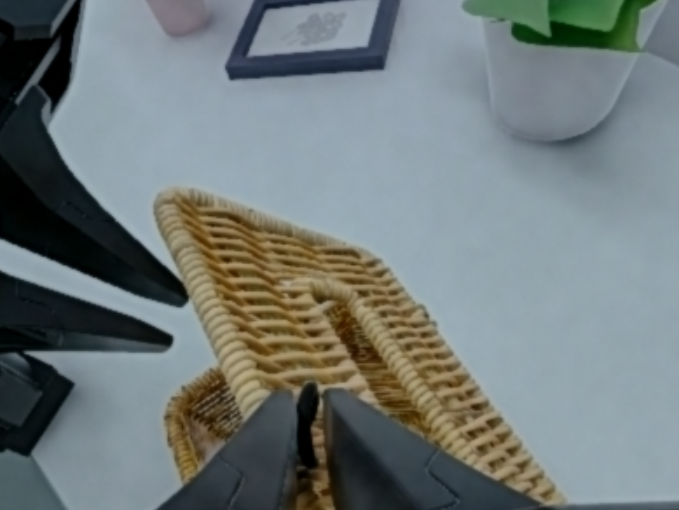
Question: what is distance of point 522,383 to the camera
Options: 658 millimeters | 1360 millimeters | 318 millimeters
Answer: 318 millimeters

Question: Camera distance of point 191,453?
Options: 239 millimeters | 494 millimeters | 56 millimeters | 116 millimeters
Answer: 239 millimeters

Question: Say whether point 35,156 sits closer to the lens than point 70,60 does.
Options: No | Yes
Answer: Yes

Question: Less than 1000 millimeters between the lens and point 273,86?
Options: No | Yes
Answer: Yes

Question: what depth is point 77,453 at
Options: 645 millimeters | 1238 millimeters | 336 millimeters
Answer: 336 millimeters

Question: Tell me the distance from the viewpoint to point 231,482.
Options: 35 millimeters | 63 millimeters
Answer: 63 millimeters

